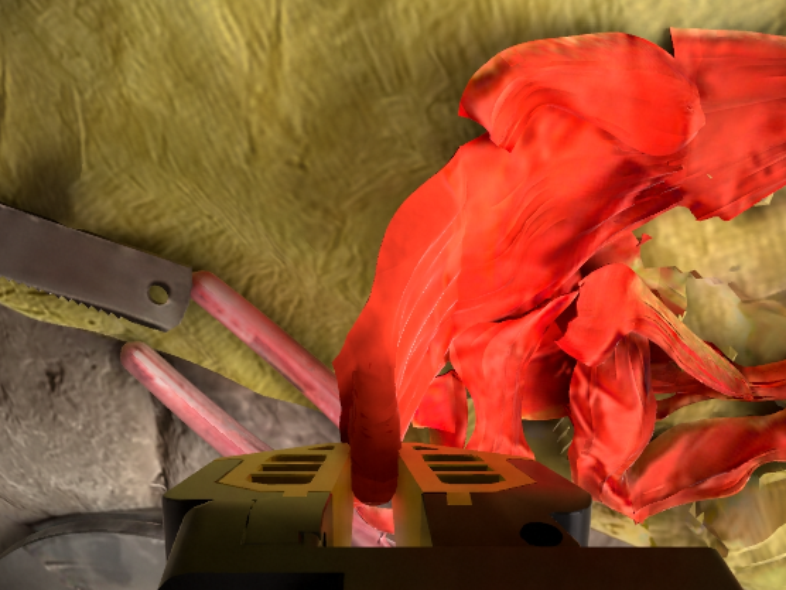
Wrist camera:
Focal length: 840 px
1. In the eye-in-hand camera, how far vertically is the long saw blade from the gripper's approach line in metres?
Up by 0.020 metres.
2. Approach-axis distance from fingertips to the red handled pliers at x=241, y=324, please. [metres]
~0.111 metres.
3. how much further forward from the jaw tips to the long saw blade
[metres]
~0.122 metres.
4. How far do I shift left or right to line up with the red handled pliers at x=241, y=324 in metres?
Left by 0.046 metres.
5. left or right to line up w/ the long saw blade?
Left.
